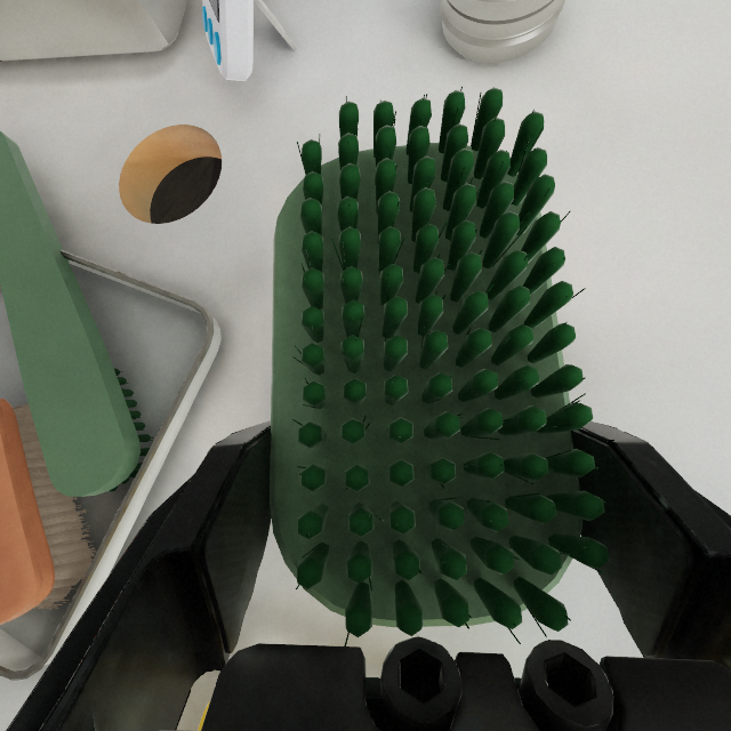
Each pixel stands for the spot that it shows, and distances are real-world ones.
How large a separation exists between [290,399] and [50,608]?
6.50 inches

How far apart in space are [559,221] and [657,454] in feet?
0.154

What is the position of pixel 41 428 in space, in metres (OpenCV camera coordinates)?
(-0.132, 0.026, 0.172)

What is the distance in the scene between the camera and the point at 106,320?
205 mm

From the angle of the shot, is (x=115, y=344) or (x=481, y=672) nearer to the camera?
(x=481, y=672)

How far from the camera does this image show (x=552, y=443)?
0.092 metres

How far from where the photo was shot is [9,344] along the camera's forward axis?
0.212m

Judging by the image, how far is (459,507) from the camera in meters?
0.072

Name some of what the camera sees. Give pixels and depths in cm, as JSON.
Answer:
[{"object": "white digital timer", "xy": [234, 46], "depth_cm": 18.7}, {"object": "green scrub brush", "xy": [432, 320], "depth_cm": 8.4}, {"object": "green handled brush", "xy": [74, 351], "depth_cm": 17.8}]

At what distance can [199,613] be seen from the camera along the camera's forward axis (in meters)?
0.065

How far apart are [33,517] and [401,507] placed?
167 millimetres

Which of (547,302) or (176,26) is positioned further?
(176,26)

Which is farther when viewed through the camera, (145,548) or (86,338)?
(86,338)

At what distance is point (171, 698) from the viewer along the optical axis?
0.205 feet

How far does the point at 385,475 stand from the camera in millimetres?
93

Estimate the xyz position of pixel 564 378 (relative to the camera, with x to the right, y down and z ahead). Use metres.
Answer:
(0.036, 0.002, 0.077)

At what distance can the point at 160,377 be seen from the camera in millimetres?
193

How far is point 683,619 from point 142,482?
0.579ft
